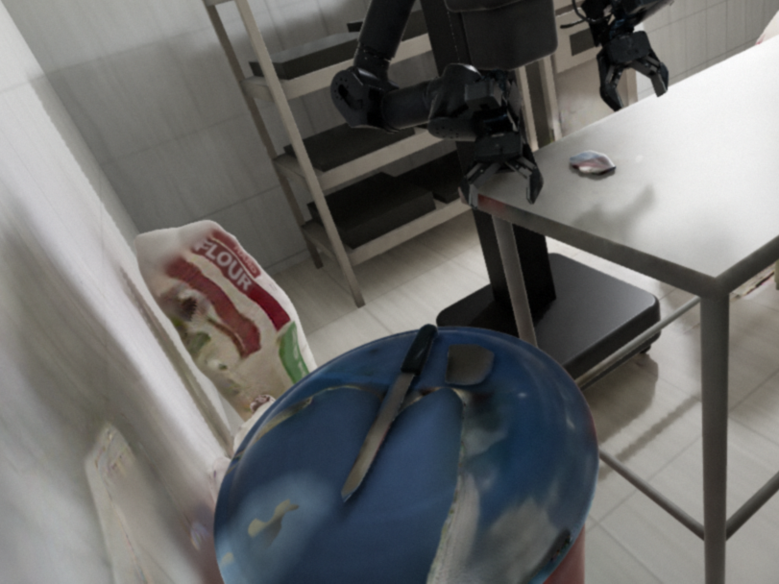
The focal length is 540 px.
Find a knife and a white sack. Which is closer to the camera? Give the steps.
Knife: pixel (415, 358), depth ≈ 90.4 cm
White sack: pixel (179, 262), depth ≈ 150.2 cm
Compare the depths: 90.4 < 150.2
Closer to the camera: knife
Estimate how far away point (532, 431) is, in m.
0.749
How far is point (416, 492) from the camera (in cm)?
70.3
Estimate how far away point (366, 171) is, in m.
2.339
